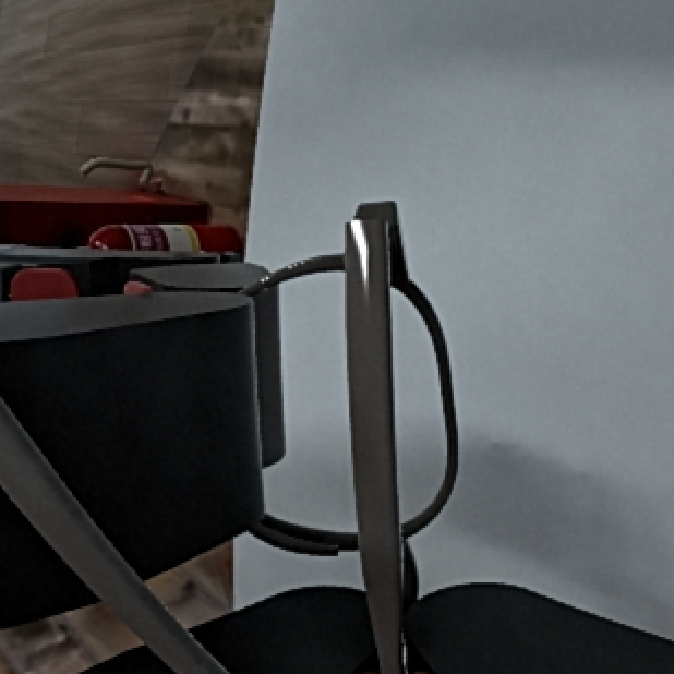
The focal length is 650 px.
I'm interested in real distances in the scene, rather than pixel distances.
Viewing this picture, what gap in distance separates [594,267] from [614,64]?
0.289ft

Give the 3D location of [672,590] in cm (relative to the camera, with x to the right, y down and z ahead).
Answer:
(14.5, 12.1, 25.5)

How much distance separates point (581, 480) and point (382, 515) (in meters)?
0.218

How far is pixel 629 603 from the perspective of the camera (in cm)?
27.0

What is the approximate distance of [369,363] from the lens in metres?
0.094

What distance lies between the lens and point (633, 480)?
0.860 feet

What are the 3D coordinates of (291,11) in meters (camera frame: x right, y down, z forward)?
(-0.032, -0.196, 0.364)

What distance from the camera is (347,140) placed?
0.345 metres

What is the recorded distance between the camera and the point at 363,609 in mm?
108

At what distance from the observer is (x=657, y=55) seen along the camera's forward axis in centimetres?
22.6

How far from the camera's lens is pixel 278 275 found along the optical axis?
115 millimetres

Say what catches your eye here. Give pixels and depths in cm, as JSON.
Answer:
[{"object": "thin frame glasses", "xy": [330, 317], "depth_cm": 11.7}]

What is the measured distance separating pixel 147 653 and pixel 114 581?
5.4 centimetres

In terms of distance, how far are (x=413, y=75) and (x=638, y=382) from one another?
0.186 m

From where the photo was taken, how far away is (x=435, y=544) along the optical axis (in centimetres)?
34.3
